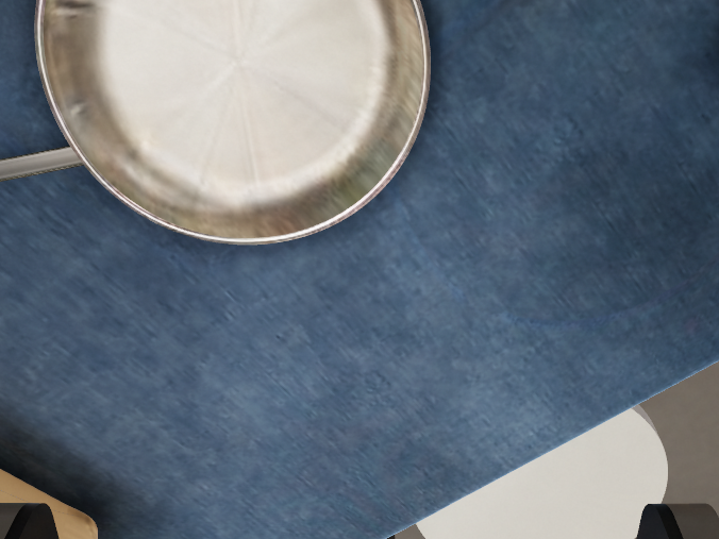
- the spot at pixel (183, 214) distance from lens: 33 centimetres
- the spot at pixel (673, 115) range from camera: 32 centimetres
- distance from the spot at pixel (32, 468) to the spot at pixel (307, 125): 22 centimetres
